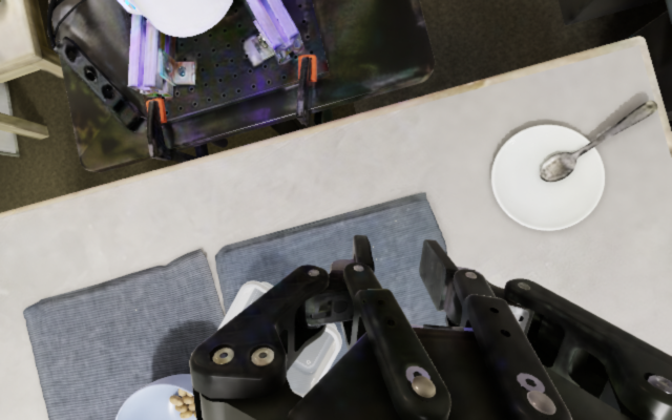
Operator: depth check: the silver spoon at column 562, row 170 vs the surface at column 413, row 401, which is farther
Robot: The silver spoon at column 562, row 170.
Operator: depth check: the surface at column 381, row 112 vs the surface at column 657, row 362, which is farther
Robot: The surface at column 381, row 112.
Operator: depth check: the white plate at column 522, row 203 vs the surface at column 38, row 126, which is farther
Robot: The surface at column 38, row 126.
